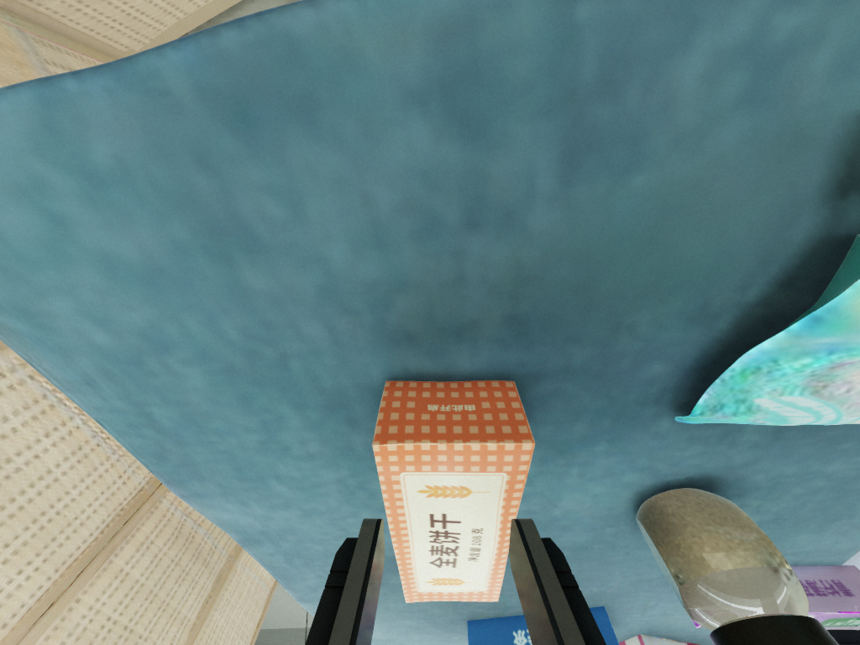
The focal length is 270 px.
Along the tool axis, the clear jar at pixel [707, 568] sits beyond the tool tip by 7.4 cm.
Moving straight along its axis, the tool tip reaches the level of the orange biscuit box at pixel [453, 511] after 6.6 cm.
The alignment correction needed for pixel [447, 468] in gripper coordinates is 0.3 cm right and 1.4 cm down.
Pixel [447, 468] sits 5.7 cm from the gripper's fingertips.
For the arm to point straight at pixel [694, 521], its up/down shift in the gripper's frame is 9.8 cm down.
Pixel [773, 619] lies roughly 25.1 cm from the fingertips.
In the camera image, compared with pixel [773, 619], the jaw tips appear higher.
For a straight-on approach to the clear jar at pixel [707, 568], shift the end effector 19.4 cm right and 11.5 cm down.
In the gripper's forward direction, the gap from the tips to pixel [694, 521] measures 9.5 cm.
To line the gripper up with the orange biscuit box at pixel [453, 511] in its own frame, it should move 0.9 cm right and 5.7 cm down.
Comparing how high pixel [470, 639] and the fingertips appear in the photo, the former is lower.
